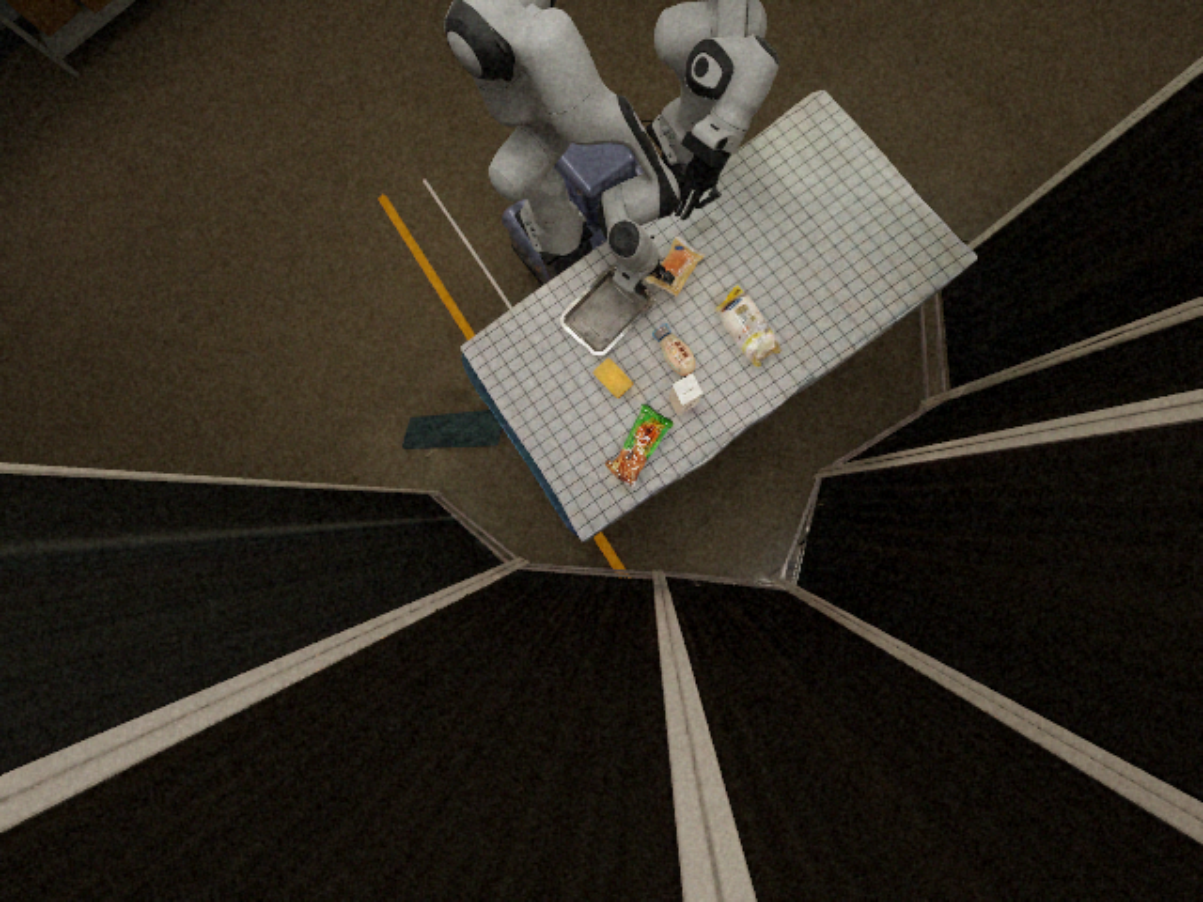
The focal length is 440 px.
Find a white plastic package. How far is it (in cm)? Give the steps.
Position in the image: (758, 344)
Opposite edges: (727, 297), (767, 356)
Size in pixels = sqrt((767 - 727)^2 + (356 - 297)^2) = 71 px
Actual size: about 21.1 cm
Depth = focal length * actual size / size in pixels = 440 * 21.1 / 71 = 130.8 cm
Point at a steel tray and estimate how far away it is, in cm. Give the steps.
Position in the image: (591, 327)
Opposite edges: (585, 289), (627, 331)
Size in pixels = sqrt((627 - 585)^2 + (331 - 289)^2) = 59 px
Actual size: about 18.4 cm
Depth = focal length * actual size / size in pixels = 440 * 18.4 / 59 = 137.2 cm
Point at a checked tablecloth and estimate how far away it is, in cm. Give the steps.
Position in the image: (811, 264)
Opposite edges: (524, 446), (901, 175)
Size in pixels = sqrt((901 - 524)^2 + (446 - 175)^2) = 464 px
Actual size: about 137.6 cm
Depth = focal length * actual size / size in pixels = 440 * 137.6 / 464 = 130.5 cm
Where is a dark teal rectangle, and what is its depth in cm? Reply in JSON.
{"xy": [438, 431], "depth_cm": 210.7}
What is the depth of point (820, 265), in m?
1.296
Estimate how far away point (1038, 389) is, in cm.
112.6
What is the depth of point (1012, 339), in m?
1.452
